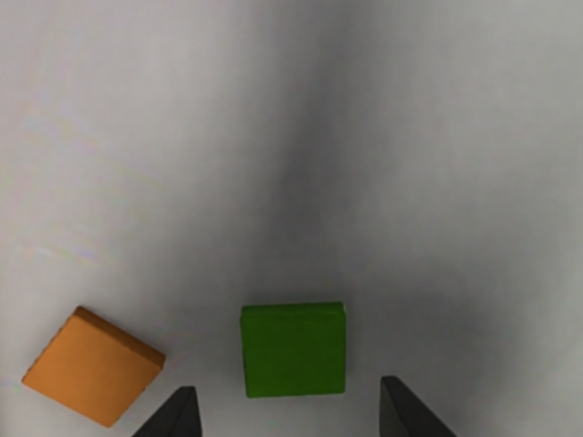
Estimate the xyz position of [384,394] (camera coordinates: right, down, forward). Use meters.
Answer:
(0.017, 0.032, 0.098)

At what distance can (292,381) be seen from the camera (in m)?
0.135

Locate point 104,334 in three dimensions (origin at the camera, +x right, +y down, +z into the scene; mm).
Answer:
(-44, 27, 129)

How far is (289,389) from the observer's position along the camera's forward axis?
0.136m

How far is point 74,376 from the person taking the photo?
0.437 ft

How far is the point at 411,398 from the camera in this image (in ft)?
0.292

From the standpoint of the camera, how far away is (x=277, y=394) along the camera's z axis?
0.449 feet

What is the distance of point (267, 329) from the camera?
12.9cm

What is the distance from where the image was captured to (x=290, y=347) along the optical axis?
0.430ft

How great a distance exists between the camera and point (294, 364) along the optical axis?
133mm

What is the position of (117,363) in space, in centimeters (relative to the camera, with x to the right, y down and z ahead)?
(-4.2, 3.5, 13.2)

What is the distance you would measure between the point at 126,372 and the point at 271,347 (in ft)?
0.118

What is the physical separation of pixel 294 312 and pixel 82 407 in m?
0.060

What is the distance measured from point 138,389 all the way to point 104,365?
0.011m

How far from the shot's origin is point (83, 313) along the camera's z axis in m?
0.129
